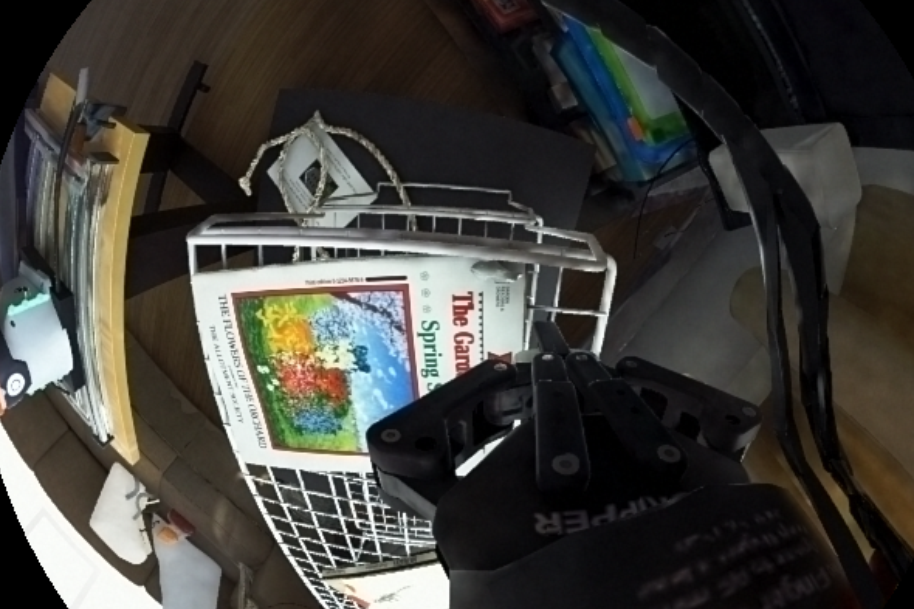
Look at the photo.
**Question:** Checking alignment with the surface at 580,174: does the arm go left or right? Reply in plain English.
**Answer:** Pretty sure it's right.

**Question:** The surface at 369,189 — how much sideways and how much up or down to line up? Round it. Reply in plain English.
**Answer:** Roughly 20cm left and 8cm up.

**Question:** To aim straight at the surface at 580,174, how far up or down in the tool frame should the gripper travel? Round it. Reply in plain English.
**Answer:** Moving 11cm up aligns it.

**Question:** How far is it from the fingertips to the surface at 515,165? Round it. Reply in plain English.
**Answer:** I estimate 40cm.

**Question:** Along the approach axis, how far is the surface at 580,174 ahead of the jaws? Round it. Reply in plain English.
**Answer:** Something like 39cm.

